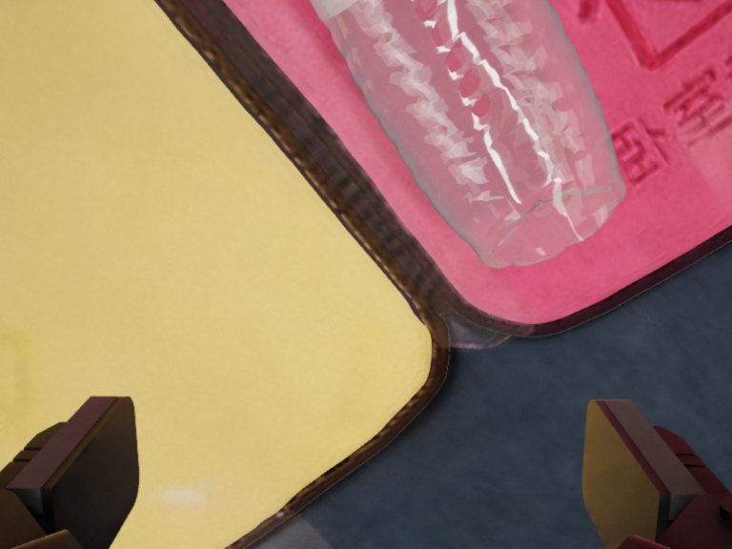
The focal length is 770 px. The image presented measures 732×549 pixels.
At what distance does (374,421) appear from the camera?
1.172ft

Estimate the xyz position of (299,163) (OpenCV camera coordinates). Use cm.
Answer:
(-2.6, -4.4, 30.7)

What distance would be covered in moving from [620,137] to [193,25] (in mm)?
171

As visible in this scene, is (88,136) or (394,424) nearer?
(88,136)

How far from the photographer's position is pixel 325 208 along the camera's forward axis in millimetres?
316

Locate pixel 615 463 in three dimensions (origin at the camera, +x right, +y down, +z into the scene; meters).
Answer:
(0.041, 0.031, 0.128)

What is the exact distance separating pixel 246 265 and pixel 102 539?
0.658ft

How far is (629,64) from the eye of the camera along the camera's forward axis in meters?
0.30

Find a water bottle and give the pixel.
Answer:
(480,132)

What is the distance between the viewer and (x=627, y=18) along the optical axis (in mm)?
289

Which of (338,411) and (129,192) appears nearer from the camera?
(129,192)

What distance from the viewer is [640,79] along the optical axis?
0.30 meters

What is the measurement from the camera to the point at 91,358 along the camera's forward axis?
33.8 centimetres

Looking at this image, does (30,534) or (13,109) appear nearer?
(30,534)

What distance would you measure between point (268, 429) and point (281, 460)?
0.02 m

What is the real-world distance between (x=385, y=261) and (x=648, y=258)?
0.11 m

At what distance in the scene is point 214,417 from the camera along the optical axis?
0.35 m

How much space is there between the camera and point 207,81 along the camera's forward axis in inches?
11.56
